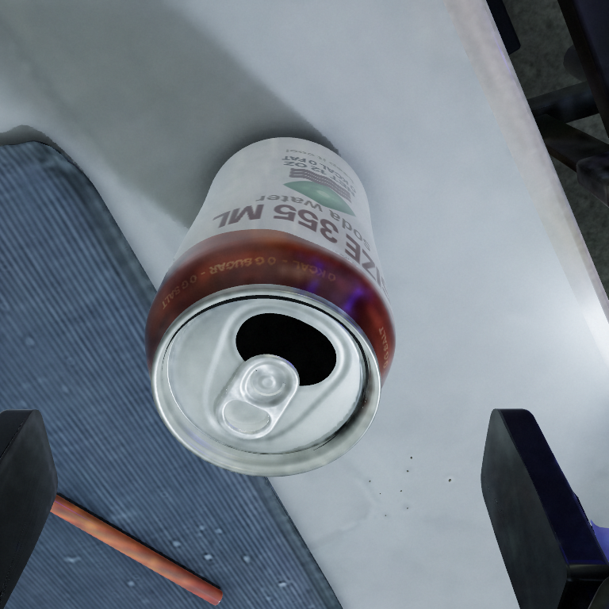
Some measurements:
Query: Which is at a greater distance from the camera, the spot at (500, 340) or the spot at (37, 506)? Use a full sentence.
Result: Out of the spot at (500, 340) and the spot at (37, 506), the one further from the camera is the spot at (500, 340).
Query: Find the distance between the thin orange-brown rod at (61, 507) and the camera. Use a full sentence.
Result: From where the picture was taken, the thin orange-brown rod at (61, 507) is about 32.0 cm away.
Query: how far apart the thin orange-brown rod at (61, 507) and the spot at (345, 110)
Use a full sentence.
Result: Going straight from the thin orange-brown rod at (61, 507) to the spot at (345, 110) covers 24.8 cm.
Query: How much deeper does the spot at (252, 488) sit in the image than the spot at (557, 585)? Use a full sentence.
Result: In this image, the spot at (252, 488) is behind the spot at (557, 585) by roughly 23.5 cm.
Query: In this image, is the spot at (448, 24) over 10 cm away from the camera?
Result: yes
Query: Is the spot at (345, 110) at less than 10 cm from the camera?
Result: no
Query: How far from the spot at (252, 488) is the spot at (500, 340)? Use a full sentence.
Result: The straight-line distance between the spot at (500, 340) and the spot at (252, 488) is 14.9 cm.
